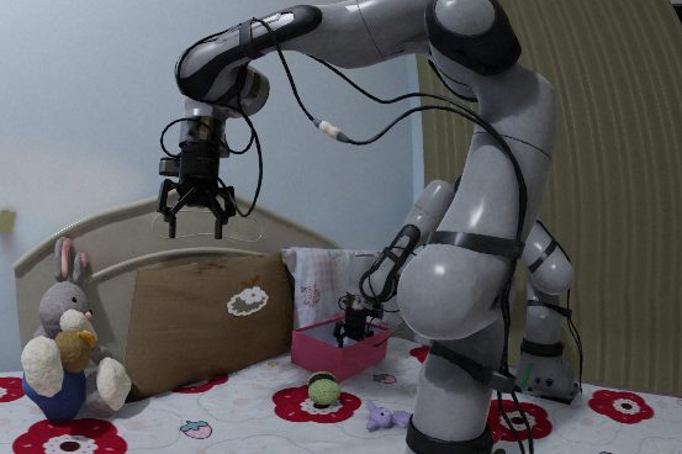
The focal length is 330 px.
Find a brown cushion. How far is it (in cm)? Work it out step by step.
Position in the image: (207, 342)
Opposite edges: (198, 262), (214, 377)
Apparent span = √((214 - 198)² + (377 - 262)²) = 116 px
Physical span ≈ 34.1 cm
Depth = focal length × physical span / apparent span = 330 × 34.1 / 116 = 97.0 cm
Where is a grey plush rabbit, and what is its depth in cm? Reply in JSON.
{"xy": [69, 321], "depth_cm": 60.0}
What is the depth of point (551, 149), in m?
0.284
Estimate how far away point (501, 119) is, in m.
0.295
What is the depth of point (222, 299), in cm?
95.7
